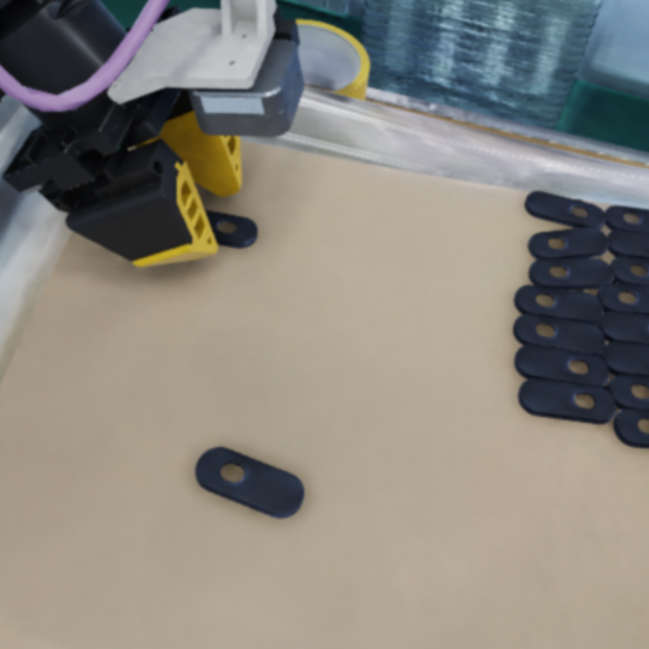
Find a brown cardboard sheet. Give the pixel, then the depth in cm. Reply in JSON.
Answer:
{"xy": [472, 504], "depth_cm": 38.1}

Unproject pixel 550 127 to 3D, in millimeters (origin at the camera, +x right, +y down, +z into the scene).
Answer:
(452, -393, 1582)

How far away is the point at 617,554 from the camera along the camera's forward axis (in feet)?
1.22

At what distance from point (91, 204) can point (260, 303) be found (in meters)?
0.10

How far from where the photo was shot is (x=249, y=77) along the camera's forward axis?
13.16 inches

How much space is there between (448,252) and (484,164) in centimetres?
8.2

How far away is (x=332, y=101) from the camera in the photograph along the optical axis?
0.51 meters

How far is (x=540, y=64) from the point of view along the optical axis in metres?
1.47

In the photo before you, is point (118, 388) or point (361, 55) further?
point (361, 55)

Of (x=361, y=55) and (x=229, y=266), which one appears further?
(x=361, y=55)

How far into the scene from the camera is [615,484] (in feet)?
1.28

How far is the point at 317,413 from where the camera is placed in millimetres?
402

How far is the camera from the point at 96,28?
0.36 metres

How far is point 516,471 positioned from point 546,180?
20.4cm

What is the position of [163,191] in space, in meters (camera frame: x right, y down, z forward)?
(-0.070, -0.060, 0.374)

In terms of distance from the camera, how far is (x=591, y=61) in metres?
1.76
